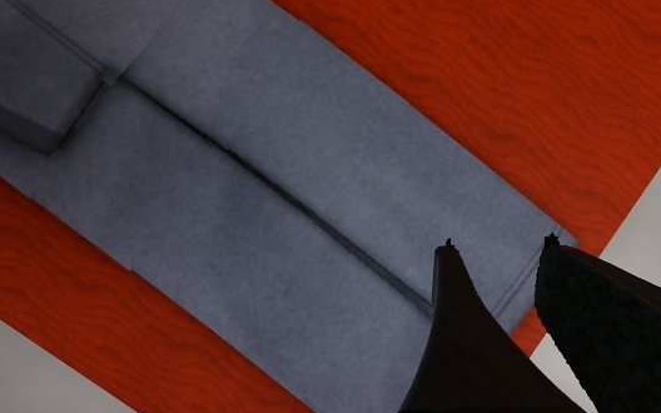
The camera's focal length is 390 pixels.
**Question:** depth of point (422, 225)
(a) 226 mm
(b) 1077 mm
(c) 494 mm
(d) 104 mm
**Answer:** (a) 226 mm

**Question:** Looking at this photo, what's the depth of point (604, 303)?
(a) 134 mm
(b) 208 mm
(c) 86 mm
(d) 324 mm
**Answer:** (c) 86 mm

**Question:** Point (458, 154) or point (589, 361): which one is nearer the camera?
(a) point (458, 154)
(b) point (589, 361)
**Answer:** (b) point (589, 361)

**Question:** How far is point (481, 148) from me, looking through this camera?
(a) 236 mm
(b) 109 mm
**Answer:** (a) 236 mm

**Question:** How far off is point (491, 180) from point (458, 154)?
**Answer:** 25 mm

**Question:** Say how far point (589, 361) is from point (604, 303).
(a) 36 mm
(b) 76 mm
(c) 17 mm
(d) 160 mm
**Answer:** (c) 17 mm

